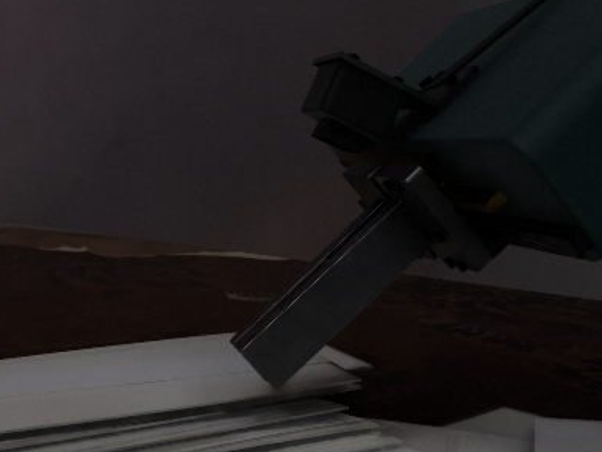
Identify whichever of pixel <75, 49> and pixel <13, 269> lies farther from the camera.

Pixel <75, 49>

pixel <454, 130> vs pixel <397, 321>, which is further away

Pixel <397, 321>

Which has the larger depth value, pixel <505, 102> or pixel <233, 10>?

Pixel <233, 10>

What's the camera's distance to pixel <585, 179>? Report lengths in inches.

9.6 inches

